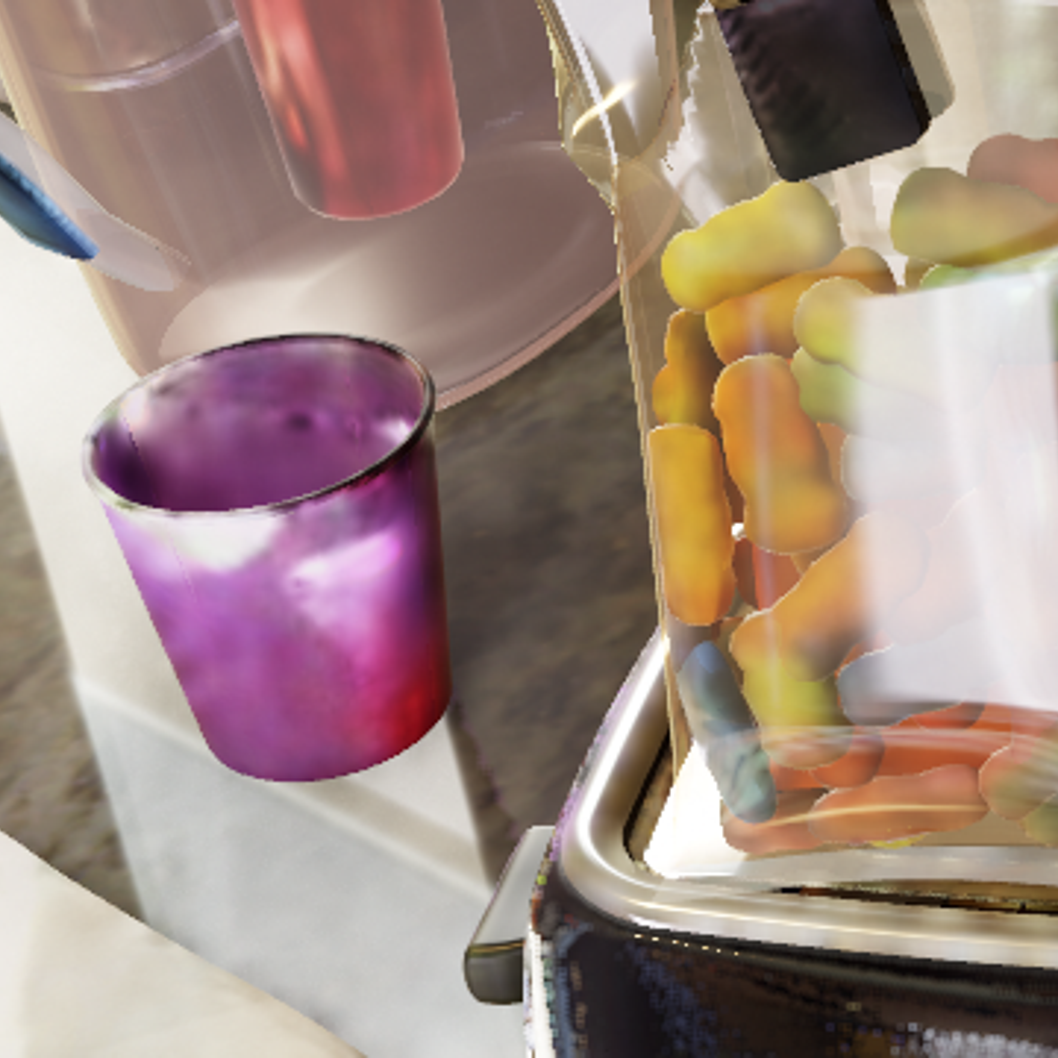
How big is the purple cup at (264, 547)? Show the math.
Real span ≈ 10.5 cm
Edges: (253, 338), (277, 781)
Span in the image = √((277 − 253)² + (781 − 338)²) = 444 px
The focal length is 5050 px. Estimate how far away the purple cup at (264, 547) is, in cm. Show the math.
Distance = focal length × real span ÷ span in the image = 5050 × 10.5 ÷ 444 = 119.4 cm
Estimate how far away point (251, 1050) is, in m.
1.10
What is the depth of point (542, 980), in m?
0.82
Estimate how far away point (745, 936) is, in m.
0.80
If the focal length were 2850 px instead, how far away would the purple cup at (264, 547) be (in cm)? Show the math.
Distance = focal length × real span ÷ span in the image = 2850 × 10.5 ÷ 444 = 67.4 cm
